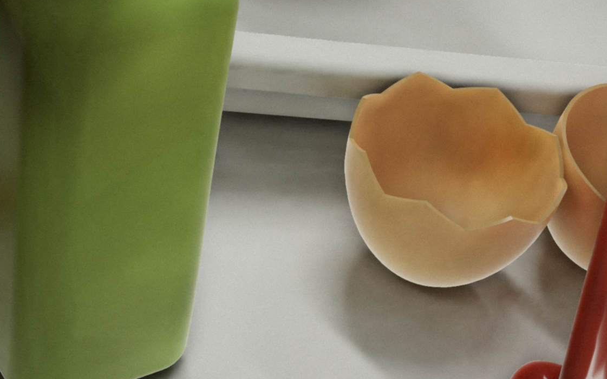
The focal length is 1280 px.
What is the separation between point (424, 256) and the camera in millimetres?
245

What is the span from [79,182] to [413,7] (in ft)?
0.576

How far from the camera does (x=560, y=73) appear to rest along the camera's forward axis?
285 mm

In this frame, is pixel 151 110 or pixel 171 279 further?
pixel 171 279

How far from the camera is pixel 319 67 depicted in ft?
0.881

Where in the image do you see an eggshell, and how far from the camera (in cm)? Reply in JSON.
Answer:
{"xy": [415, 163], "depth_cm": 27.6}

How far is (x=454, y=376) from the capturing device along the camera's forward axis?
25.1 centimetres

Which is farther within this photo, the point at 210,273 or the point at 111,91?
the point at 210,273

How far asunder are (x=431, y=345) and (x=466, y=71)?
6.2cm

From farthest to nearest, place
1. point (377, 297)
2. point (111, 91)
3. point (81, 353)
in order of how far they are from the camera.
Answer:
1. point (377, 297)
2. point (81, 353)
3. point (111, 91)

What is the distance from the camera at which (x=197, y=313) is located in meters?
0.250

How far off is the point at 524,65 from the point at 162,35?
0.127m

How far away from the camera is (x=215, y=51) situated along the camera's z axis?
7.37 inches

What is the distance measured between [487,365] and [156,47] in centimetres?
11.0

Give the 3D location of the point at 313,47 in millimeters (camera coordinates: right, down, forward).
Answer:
(2, -30, 273)

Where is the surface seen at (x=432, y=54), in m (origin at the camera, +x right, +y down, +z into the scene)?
(0.028, -0.030, 0.280)

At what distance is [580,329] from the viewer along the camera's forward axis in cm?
21.4

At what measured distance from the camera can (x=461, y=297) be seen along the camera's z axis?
0.881ft
